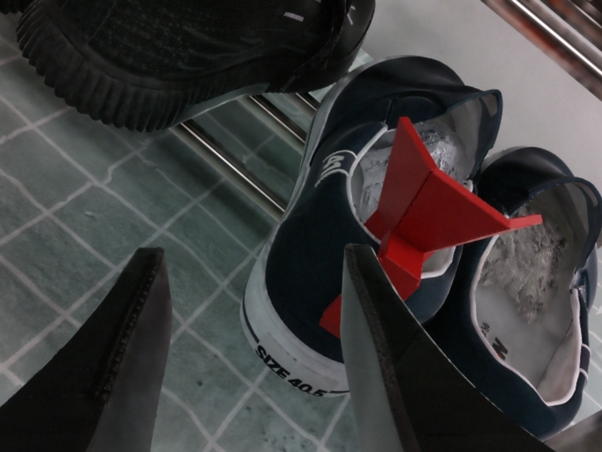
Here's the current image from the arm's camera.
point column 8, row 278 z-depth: 305 mm
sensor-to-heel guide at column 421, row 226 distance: 210 mm
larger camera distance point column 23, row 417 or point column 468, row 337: point column 468, row 337
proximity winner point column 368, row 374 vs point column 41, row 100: point column 368, row 374
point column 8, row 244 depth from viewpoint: 317 mm
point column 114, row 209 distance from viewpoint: 365 mm
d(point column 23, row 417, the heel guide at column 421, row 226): 142 mm
